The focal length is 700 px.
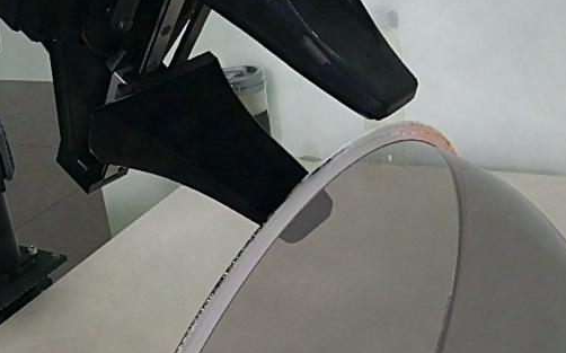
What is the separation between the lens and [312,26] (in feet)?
0.580

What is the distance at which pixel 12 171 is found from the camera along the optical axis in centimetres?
70.7

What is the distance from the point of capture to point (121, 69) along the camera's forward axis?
22.6 cm

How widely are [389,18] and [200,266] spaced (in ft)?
1.261

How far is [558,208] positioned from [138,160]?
710 mm

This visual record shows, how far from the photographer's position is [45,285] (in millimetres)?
787

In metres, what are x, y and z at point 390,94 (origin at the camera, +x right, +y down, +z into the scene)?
(0.027, -0.021, 0.173)

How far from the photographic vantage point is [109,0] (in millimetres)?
200

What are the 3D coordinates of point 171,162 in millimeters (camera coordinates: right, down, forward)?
(-33, -4, 210)

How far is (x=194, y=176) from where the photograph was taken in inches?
8.24

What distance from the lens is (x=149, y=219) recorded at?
2.977 feet

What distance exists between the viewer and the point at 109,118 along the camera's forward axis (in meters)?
0.207

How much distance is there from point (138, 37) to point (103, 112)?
34mm

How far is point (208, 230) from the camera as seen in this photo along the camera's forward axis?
33.94 inches

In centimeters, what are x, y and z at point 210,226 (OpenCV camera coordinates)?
(-9.0, 6.0, 87.2)
